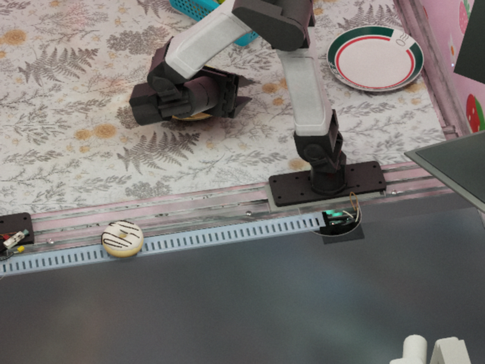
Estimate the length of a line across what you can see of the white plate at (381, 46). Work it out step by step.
Actual size ≈ 18.0 cm
Opposite edges: (326, 58), (423, 58)
Size in the image = 423 - 326 = 97 px
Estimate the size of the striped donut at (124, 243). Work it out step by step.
Actual size ≈ 7.2 cm
Opposite edges: (100, 238), (143, 238)
Size in the image = 143 - 100 = 43 px
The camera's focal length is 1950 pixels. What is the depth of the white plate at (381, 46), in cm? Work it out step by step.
Distance = focal length × actual size / size in the image = 1950 × 18.0 / 97 = 361.9 cm
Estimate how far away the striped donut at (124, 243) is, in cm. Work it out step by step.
Distance = focal length × actual size / size in the image = 1950 × 7.2 / 43 = 326.5 cm
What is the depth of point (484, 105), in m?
3.452
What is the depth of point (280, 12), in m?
3.110
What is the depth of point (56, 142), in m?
3.497
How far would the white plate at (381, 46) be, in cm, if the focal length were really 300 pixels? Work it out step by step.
Distance = focal length × actual size / size in the image = 300 × 18.0 / 97 = 55.7 cm
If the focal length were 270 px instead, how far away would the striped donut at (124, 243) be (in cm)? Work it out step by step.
Distance = focal length × actual size / size in the image = 270 × 7.2 / 43 = 45.2 cm
